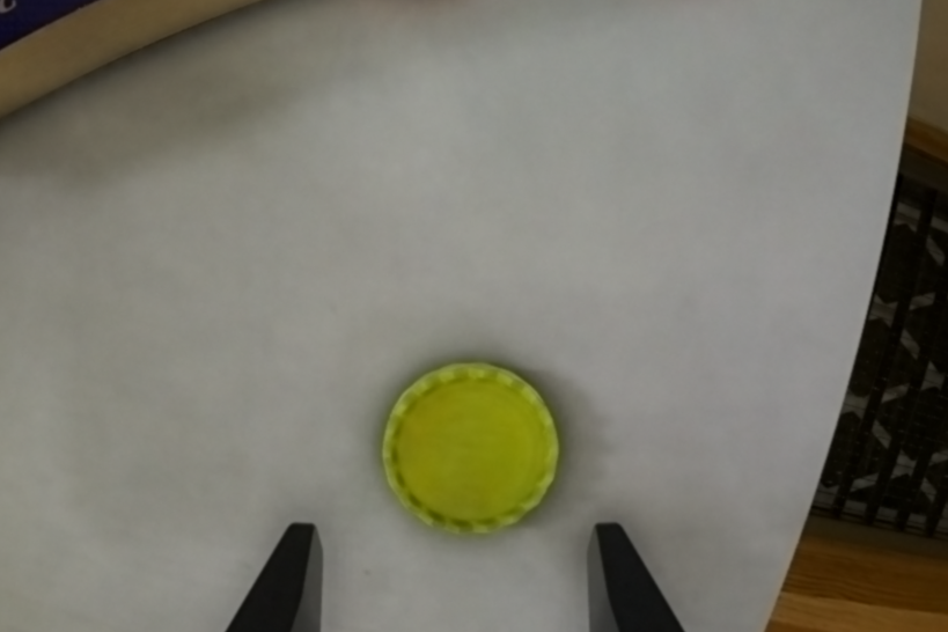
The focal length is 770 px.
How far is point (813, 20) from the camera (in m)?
0.130
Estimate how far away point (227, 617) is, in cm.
15.1
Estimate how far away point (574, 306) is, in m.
0.139
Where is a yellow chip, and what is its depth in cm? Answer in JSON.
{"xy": [457, 425], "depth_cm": 13.8}
